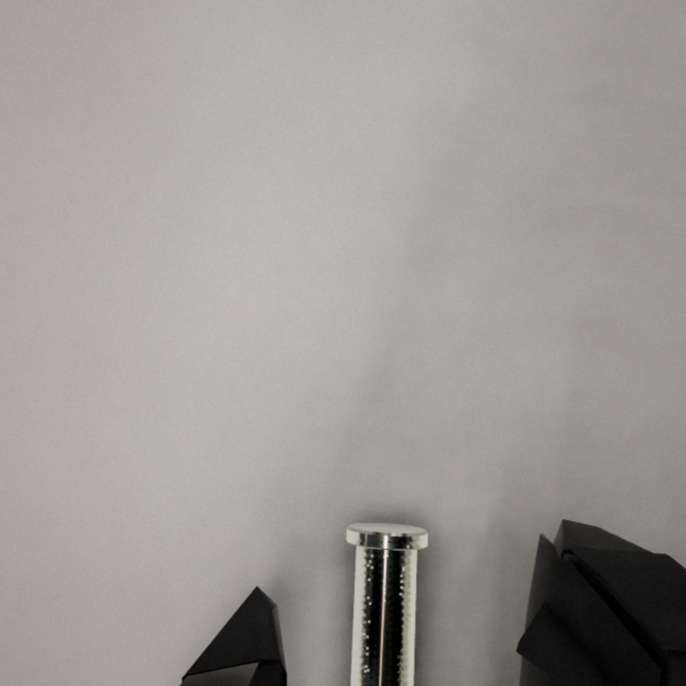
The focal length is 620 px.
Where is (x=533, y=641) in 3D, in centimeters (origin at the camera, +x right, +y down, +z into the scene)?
(2.2, 3.5, 7.2)

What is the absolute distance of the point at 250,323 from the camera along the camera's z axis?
13.7cm

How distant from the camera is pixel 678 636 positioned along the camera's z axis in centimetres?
6.0

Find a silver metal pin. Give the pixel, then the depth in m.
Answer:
[393,603], 0.113 m

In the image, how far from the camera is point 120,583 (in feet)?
0.413

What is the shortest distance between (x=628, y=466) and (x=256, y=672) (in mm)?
91

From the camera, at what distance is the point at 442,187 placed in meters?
0.144

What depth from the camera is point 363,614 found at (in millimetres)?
114

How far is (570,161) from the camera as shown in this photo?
0.480 ft

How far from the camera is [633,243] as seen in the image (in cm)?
14.3

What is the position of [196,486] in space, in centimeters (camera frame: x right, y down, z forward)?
(-3.1, 3.0, 13.0)

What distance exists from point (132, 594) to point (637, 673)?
0.321 ft

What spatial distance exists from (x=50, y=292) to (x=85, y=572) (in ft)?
0.200

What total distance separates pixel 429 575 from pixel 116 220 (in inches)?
4.11

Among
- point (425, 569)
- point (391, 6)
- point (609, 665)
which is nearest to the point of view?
point (609, 665)

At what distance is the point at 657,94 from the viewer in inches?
5.92

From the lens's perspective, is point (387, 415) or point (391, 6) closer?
point (387, 415)
